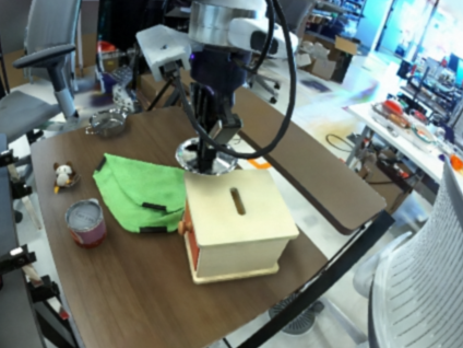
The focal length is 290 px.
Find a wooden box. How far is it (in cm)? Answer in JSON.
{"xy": [252, 231], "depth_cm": 39.8}
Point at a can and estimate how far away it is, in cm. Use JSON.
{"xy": [94, 241], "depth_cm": 44.8}
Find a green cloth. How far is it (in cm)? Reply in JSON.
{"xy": [154, 195], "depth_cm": 55.3}
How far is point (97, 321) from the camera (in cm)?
37.9
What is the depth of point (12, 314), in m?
0.31
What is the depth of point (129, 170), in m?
0.59
